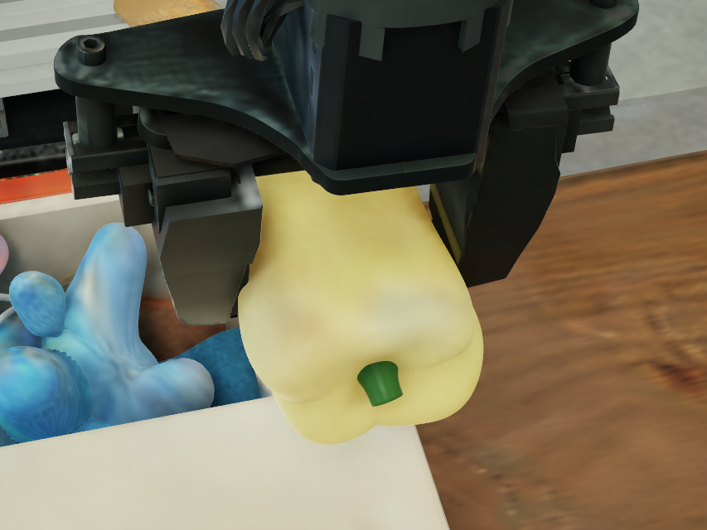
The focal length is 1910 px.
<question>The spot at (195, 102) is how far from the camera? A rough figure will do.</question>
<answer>31cm</answer>
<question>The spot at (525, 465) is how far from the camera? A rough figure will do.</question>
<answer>52cm</answer>
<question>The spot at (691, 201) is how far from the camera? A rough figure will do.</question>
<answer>59cm</answer>
